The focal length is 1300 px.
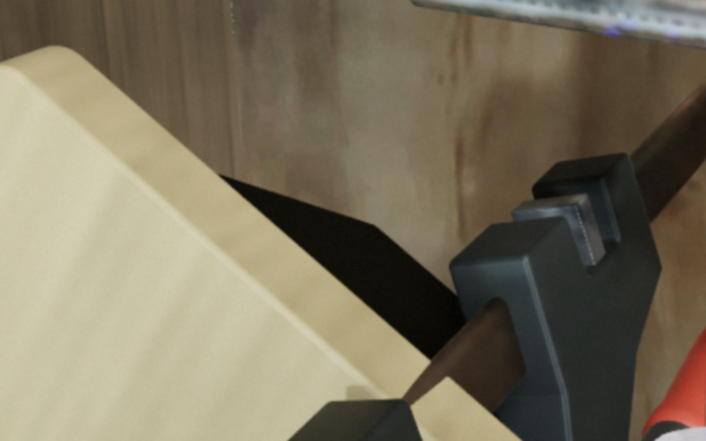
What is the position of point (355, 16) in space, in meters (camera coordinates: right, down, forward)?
(0.003, -0.188, 1.193)

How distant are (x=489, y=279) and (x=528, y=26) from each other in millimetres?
850

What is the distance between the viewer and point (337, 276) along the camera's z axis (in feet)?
0.986

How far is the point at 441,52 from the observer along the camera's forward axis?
1.158 m

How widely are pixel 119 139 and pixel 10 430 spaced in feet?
0.278

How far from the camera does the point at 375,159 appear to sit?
124.2 centimetres

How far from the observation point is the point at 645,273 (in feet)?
1.038

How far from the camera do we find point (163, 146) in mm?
271

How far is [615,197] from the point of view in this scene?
0.308m

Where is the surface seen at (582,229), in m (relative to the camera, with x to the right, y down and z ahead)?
(0.053, 0.002, 0.297)

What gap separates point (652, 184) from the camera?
13.54 inches

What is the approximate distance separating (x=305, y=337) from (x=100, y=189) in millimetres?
53

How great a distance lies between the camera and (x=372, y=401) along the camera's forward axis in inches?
9.43

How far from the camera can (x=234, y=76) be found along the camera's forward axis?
4.254 ft

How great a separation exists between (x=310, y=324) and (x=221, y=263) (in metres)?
0.021

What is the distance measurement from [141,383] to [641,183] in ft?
0.461

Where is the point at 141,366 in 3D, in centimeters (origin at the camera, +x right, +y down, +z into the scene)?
(-4.4, 3.1, 27.9)

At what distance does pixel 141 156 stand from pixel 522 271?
0.271 ft
